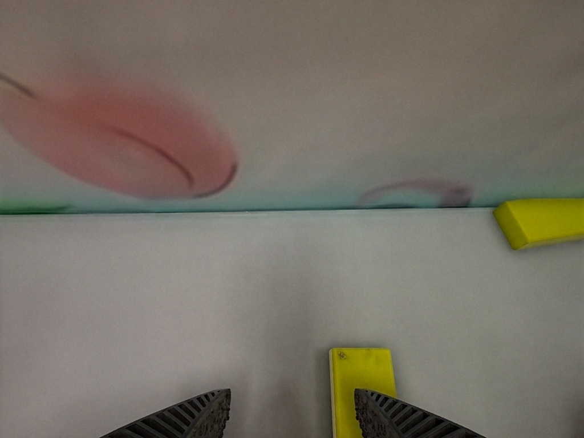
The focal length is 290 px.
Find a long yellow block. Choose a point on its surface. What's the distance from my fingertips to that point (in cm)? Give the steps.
Where the fingertips would meet: at (292, 396), depth ≈ 12.1 cm
Long yellow block: at (541, 215), depth ≈ 18.7 cm
Forward = object depth - fingertip depth = 18.7 - 12.1 = 6.6 cm
Right of the fingertips ≈ 15.9 cm
Down from the fingertips ≈ -7.6 cm
Straight-line distance = √(forward² + right² + down²) = √(6.6² + 15.9² + (-7.6)²) = 18.8 cm
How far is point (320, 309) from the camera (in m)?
0.174
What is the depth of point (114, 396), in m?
0.153
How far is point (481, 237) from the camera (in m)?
0.196
